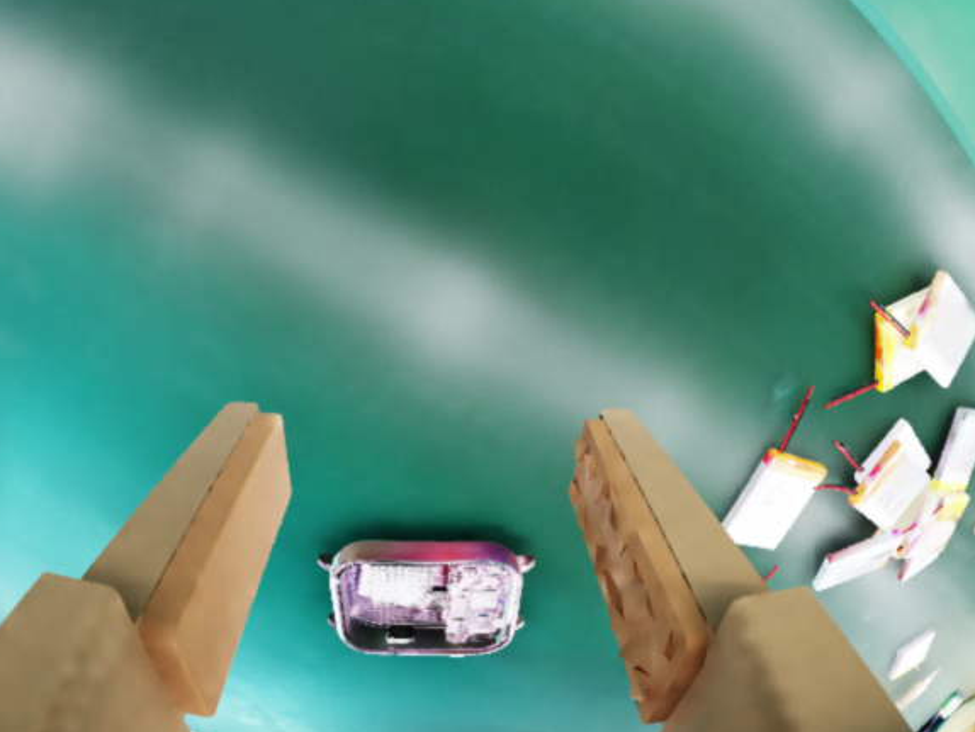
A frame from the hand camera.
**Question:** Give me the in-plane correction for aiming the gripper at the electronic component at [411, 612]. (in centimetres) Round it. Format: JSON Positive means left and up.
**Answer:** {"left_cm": 1, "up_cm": -7}

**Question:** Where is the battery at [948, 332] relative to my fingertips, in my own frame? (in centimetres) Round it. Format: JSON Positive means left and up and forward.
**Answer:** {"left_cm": -13, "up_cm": 1, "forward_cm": 3}

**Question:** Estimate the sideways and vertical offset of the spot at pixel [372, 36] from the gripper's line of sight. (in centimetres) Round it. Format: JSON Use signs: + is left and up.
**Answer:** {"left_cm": 1, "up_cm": 6}

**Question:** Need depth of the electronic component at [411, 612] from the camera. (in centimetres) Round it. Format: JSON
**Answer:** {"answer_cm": 13}

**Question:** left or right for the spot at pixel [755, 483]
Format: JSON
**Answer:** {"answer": "right"}

